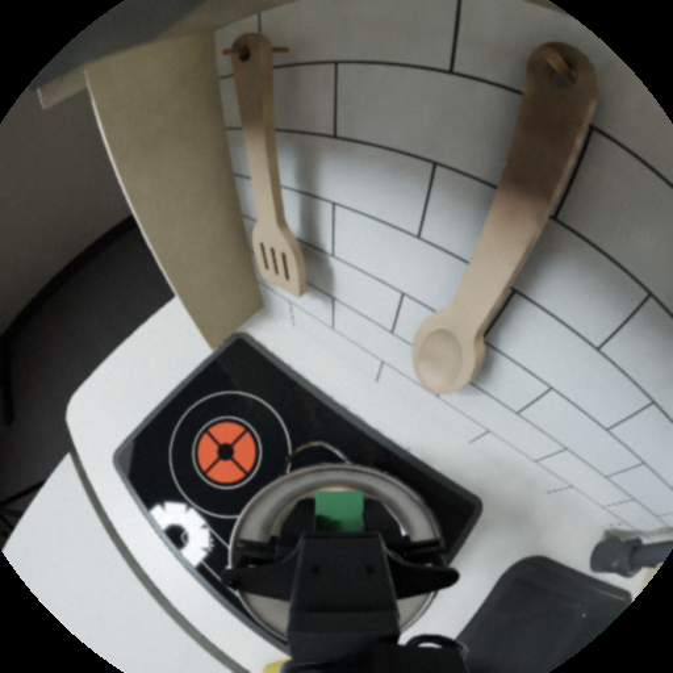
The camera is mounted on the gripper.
farther from camera: the wooden spoon at pixel (448,350) than the wooden slotted spatula at pixel (278,249)? Yes or no? no
From the camera's point of view, is the point at (370,362) more than 28 centimetres away? Yes or no? no
Give an estimate of the distance between the wooden spoon at pixel (448,350) and the wooden slotted spatula at pixel (278,249). approx 10.6 centimetres
Between the point at (412,137) and the point at (514,465), how far is it? It comes to 23.8 centimetres.
Estimate depth: the point at (278,117). It's roughly 11.0 centimetres from the lens.
